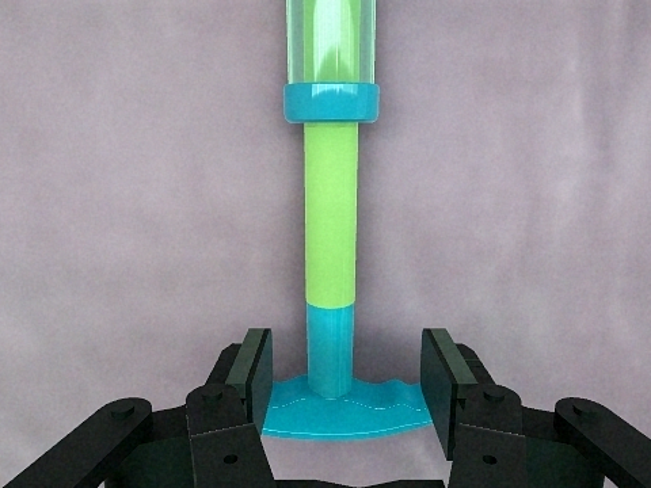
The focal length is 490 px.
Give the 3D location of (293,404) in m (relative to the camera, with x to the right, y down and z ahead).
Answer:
(-0.012, 0.061, 0.184)

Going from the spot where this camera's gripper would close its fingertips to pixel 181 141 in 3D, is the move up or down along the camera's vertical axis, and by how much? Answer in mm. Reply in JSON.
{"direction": "up", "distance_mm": 75}

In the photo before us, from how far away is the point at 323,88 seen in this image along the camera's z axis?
0.485ft

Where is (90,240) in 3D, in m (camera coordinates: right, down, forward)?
(-0.092, -0.001, 0.192)

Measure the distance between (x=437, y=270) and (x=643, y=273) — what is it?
82mm

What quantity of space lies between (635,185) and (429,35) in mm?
97

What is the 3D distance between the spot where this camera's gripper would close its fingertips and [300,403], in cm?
4.0

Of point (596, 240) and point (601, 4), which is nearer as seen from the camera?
point (601, 4)

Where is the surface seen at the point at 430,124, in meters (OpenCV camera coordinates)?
(0.039, -0.044, 0.180)

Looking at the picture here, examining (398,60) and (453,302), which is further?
(453,302)

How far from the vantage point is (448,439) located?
0.124 metres

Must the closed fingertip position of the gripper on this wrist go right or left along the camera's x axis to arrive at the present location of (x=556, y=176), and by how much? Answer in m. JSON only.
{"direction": "right", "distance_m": 0.081}

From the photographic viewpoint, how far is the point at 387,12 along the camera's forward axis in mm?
171

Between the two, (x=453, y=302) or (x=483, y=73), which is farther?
(x=453, y=302)

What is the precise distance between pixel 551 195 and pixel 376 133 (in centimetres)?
7.1

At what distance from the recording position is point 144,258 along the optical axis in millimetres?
193

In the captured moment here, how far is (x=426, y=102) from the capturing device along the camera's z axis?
178mm

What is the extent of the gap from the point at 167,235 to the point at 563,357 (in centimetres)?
16.9

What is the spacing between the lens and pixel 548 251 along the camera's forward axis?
0.626 feet

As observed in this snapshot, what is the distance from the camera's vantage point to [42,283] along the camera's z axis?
0.645ft

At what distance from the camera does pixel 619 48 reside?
171 millimetres

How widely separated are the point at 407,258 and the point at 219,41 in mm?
106

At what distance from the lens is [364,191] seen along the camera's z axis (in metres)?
0.186

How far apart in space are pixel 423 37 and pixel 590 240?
10.1 centimetres

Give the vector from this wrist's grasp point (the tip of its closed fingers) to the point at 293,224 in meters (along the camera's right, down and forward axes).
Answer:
(-0.019, -0.045, 0.034)
